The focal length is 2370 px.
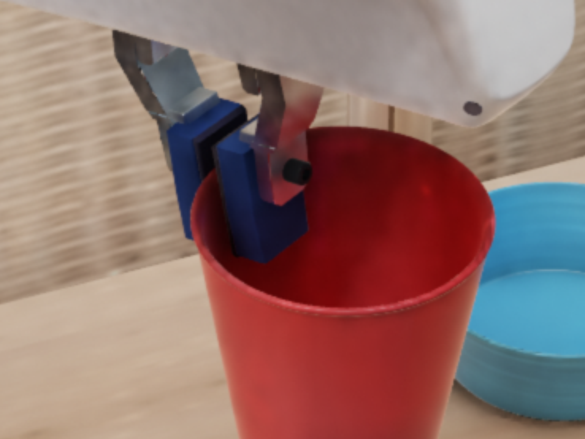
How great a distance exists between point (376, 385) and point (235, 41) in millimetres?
95

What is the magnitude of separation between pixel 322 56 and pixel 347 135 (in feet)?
0.267

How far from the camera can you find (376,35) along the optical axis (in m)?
0.542

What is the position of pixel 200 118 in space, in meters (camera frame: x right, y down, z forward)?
(-0.024, -0.027, 0.625)

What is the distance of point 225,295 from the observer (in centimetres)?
59.4

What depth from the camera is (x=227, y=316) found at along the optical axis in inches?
23.63

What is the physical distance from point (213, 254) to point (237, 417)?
4.6 centimetres

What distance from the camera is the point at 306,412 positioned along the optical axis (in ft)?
1.991

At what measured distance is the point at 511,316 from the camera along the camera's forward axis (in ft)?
3.344

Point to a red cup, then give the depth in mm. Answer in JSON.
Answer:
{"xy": [379, 255], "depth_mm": 653}

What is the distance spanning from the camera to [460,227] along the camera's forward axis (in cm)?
62.7

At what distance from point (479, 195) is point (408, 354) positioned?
1.93 inches

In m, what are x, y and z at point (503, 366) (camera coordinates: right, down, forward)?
(0.084, 0.059, 0.951)

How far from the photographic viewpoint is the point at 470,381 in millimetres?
975

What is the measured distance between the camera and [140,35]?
0.599 m
